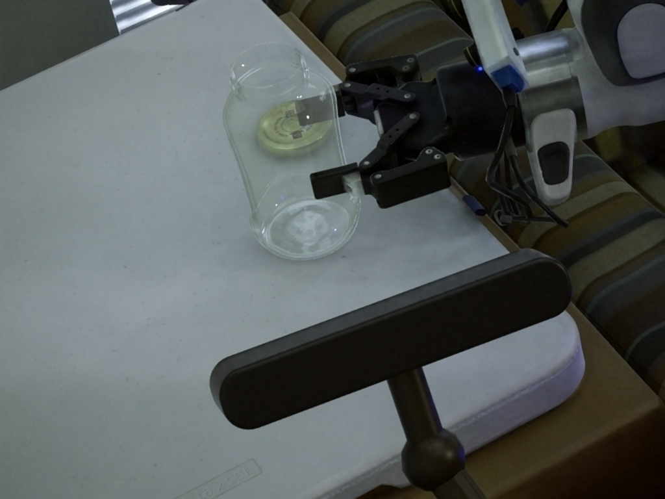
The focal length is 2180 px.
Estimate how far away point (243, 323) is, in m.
1.694
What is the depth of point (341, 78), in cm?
195.1
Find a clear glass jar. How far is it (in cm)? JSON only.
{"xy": [301, 112], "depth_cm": 164.0}
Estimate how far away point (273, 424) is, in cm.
160.9
